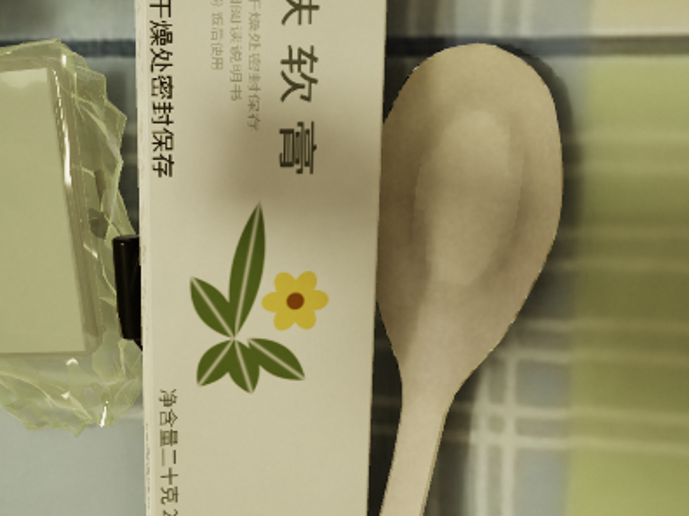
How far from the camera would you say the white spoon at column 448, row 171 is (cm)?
18.7 centimetres, roughly.

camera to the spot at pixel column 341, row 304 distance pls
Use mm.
Close to 171 millimetres.

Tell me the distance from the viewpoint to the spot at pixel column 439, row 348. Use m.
0.189 metres.

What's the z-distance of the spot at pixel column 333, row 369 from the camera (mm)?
Looks like 174 millimetres.

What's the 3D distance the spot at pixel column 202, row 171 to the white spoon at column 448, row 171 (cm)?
Looks like 4.9 centimetres.

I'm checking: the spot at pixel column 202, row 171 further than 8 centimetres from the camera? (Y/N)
Y

